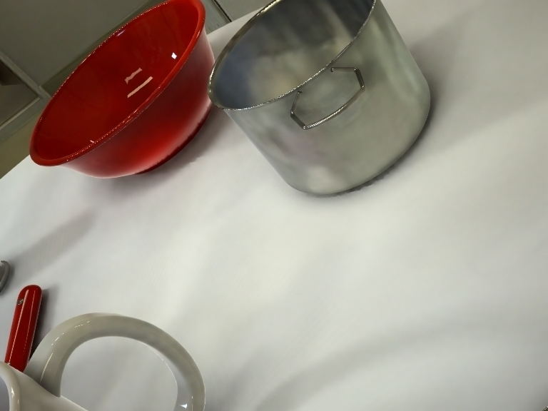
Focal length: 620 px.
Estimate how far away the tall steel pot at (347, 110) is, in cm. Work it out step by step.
Real size: about 8.5 cm
Opposite edges: (258, 150), (394, 24)
Size in the image = sqrt((394 - 258)^2 + (150 - 24)^2) = 185 px
Distance = focal length * real size / size in the image = 620 * 8.5 / 185 = 28.5 cm
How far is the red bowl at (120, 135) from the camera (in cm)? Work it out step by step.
Real size: about 12.6 cm
Opposite edges: (69, 168), (205, 32)
Size in the image = sqrt((205 - 69)^2 + (168 - 32)^2) = 192 px
Distance = focal length * real size / size in the image = 620 * 12.6 / 192 = 40.7 cm
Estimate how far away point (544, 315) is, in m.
0.210
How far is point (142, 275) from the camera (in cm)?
36.6
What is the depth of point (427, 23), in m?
0.361
